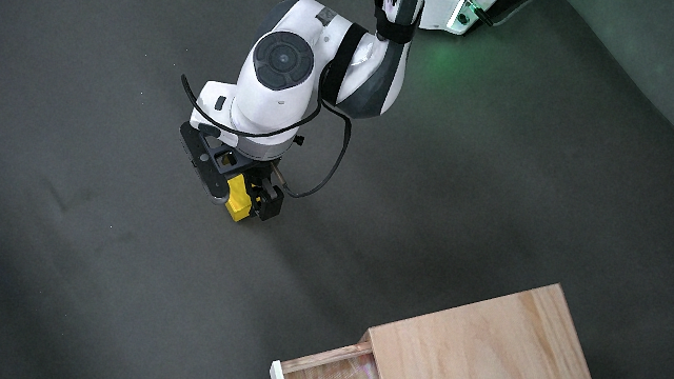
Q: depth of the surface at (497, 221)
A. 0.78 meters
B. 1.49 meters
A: B
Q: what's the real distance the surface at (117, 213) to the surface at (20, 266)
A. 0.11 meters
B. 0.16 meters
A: B
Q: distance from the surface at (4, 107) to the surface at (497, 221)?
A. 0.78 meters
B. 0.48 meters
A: A
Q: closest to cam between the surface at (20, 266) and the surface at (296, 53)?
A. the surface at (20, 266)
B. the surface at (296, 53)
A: B
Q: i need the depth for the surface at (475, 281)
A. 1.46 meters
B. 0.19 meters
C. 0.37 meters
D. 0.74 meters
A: A
